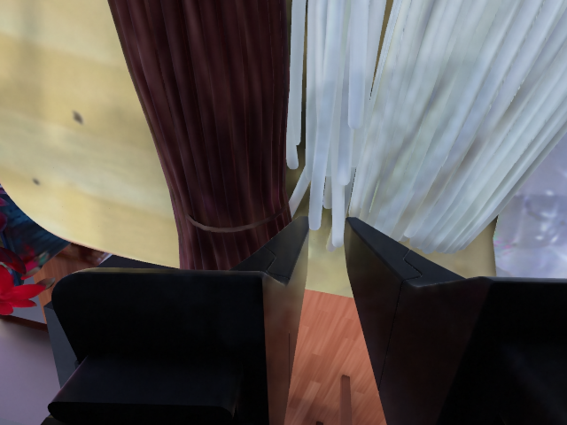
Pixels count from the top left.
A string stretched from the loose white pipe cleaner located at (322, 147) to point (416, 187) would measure 4.1 cm.
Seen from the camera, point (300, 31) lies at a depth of 12.4 cm.
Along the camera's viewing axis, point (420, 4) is 8.4 cm out.
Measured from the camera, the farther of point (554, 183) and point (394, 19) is point (554, 183).
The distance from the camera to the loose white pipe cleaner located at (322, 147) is 11.7 cm.
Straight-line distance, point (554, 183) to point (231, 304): 16.0 cm.
